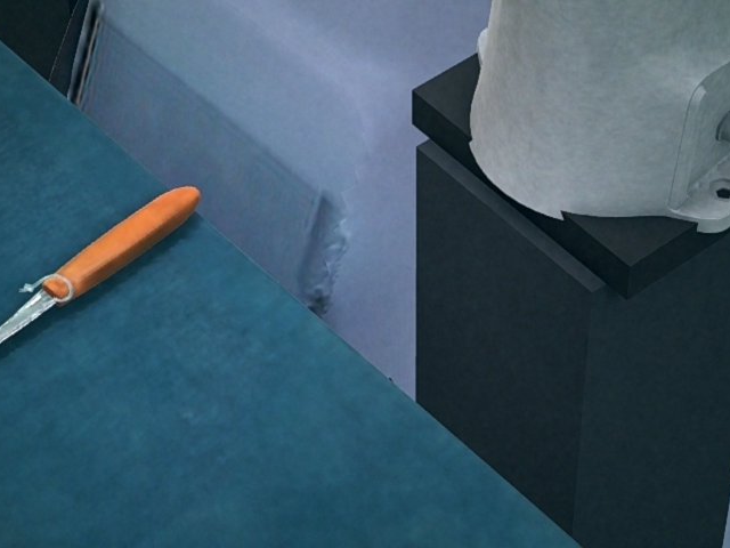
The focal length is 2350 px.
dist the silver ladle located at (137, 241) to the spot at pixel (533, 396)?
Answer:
About 0.25 metres, straight-line.
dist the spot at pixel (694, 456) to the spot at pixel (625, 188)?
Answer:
About 0.27 metres, straight-line.
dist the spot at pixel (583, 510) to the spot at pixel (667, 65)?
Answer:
About 0.31 metres, straight-line.
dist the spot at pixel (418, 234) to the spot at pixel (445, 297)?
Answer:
About 0.04 metres, straight-line.
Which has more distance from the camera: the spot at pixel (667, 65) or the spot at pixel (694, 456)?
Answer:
The farther one is the spot at pixel (694, 456).
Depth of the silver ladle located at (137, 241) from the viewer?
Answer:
The silver ladle located at (137, 241) sits about 1.21 metres away.
